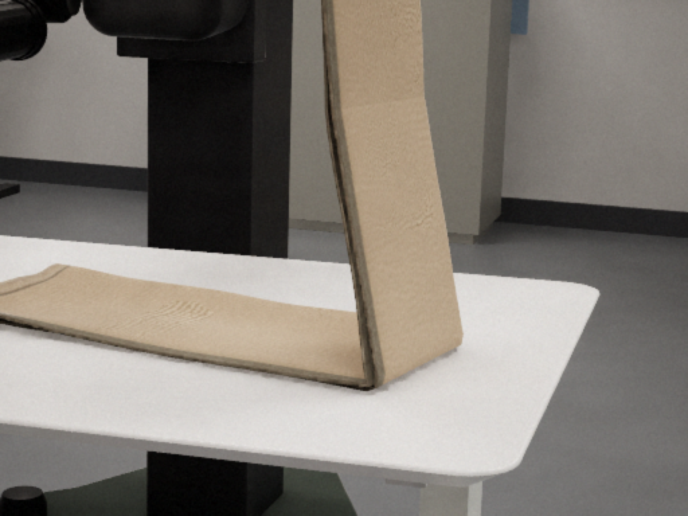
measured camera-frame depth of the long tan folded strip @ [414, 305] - 116.0 cm
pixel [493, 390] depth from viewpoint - 112.1 cm
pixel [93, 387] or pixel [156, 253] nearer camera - Pixel [93, 387]
